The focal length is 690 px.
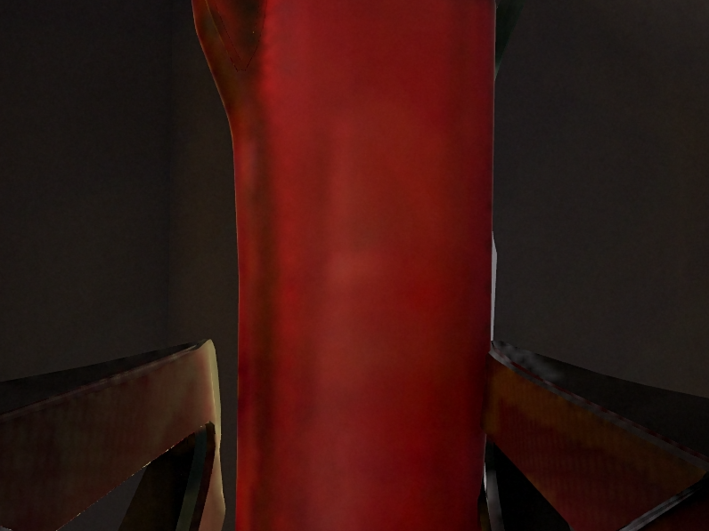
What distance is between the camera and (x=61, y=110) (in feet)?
0.41

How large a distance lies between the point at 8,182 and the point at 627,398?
0.10 metres

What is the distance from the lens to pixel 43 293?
0.12 meters

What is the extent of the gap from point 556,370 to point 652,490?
3.2cm

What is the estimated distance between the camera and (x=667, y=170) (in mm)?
117

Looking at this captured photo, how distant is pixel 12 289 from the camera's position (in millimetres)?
115

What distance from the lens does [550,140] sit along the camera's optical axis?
124 mm

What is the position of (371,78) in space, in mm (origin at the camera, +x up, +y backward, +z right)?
(23, -83, 2)

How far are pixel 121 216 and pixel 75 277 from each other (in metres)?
0.02

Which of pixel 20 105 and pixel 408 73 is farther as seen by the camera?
pixel 20 105

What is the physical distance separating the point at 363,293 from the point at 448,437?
19 mm

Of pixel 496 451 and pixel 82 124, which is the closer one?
pixel 496 451

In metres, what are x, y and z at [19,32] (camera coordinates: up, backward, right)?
(0.039, -0.117, -0.056)

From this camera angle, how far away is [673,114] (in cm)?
11.7

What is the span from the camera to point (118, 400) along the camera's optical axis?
5.8 cm

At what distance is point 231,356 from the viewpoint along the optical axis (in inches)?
5.61

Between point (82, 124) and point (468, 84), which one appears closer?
point (468, 84)

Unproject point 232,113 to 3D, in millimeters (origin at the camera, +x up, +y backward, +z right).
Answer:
(19, -85, -15)

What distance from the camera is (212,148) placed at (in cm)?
14.8

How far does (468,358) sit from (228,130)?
0.09 m
